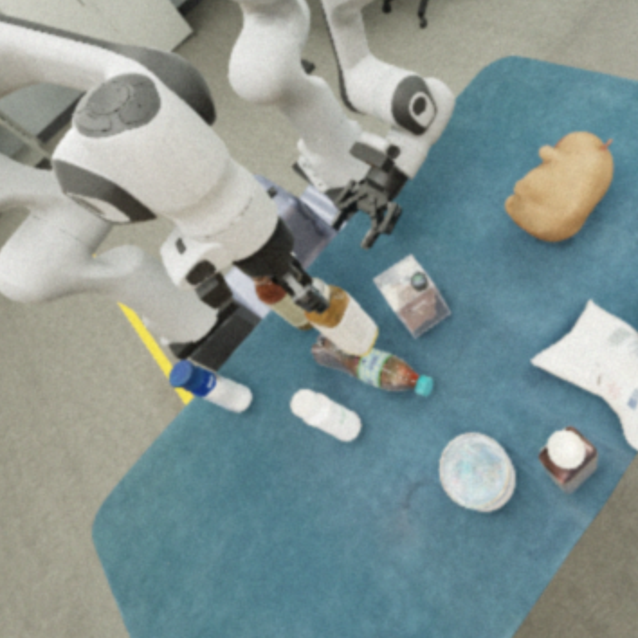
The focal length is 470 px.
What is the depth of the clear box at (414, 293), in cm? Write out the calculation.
Physical span ≈ 7.9 cm
Edges: (392, 309), (432, 282)
Span in pixels = sqrt((432 - 392)^2 + (309 - 282)^2) = 48 px
Distance = focal length * physical span / span in pixels = 470 * 7.9 / 48 = 77.4 cm
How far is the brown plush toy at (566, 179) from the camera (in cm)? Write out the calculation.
Physical span ≈ 20.0 cm
Edges: (529, 234), (596, 136)
Span in pixels = sqrt((596 - 529)^2 + (234 - 136)^2) = 119 px
Distance = focal length * physical span / span in pixels = 470 * 20.0 / 119 = 79.0 cm
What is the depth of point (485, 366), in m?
0.787
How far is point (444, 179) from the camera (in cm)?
102.5
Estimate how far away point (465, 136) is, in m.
1.066
